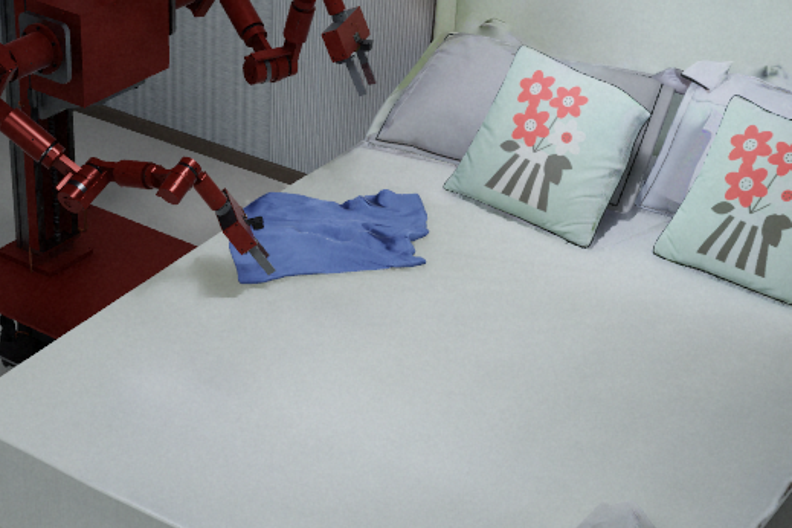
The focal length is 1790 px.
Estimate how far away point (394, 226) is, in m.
4.260
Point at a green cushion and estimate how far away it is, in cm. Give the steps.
Location: (559, 180)
Opposite edges: (516, 216), (583, 73)
Span in the image = sqrt((583 - 516)^2 + (216 - 73)^2) = 158 px
True span ≈ 38.9 cm
Distance from the camera = focal length * true span / span in the image = 1790 * 38.9 / 158 = 440.7 cm
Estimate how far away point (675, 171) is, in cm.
435.6
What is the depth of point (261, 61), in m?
4.266
